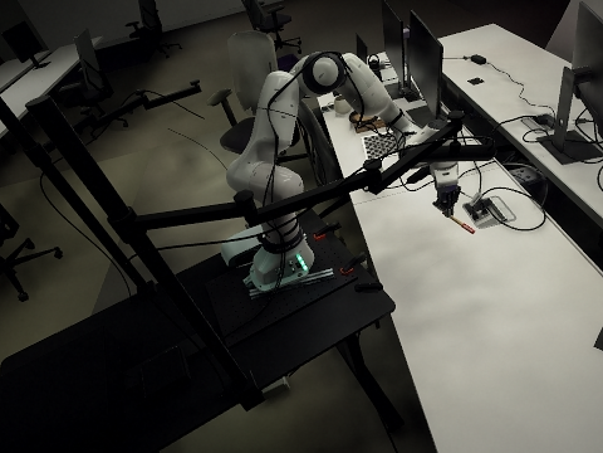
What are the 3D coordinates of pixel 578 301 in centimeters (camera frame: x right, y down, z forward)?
(84.9, 22.9, 113.2)

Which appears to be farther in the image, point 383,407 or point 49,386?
point 383,407

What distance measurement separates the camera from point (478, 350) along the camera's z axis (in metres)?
1.104

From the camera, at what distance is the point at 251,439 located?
5.971ft

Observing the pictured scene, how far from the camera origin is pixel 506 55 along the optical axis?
2.483 metres

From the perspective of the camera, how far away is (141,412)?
1.105 metres

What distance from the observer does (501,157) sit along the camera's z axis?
287.6 centimetres

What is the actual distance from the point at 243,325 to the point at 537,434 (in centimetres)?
83.7

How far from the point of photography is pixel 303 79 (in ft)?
3.338

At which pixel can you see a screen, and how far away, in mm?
(392, 33), 2194 mm

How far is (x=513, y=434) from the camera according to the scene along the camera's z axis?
92.8 cm

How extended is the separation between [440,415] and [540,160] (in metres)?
1.209

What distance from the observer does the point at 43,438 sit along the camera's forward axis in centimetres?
102.0

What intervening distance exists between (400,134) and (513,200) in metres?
0.614

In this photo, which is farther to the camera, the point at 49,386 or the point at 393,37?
the point at 393,37

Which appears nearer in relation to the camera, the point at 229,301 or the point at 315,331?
the point at 315,331

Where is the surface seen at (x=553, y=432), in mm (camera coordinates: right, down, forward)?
(617, 502, 909)

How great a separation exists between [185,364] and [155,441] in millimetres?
201
